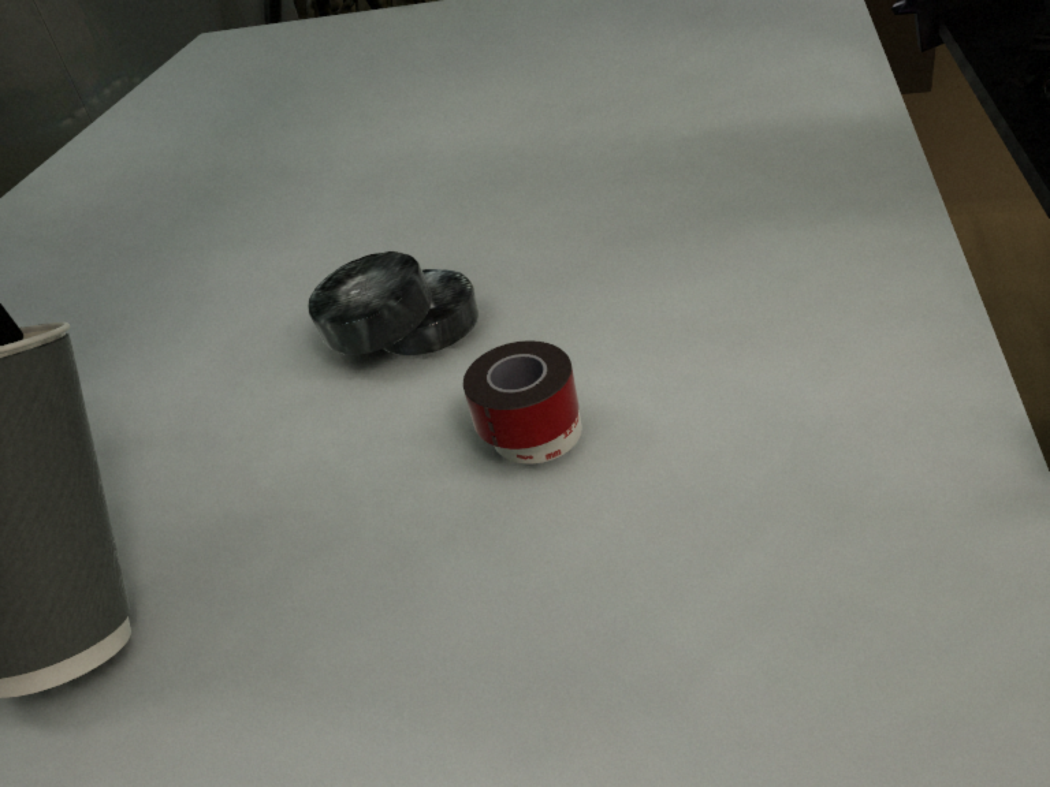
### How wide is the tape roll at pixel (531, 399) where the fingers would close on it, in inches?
2.0

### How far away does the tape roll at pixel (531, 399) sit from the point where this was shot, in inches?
16.8

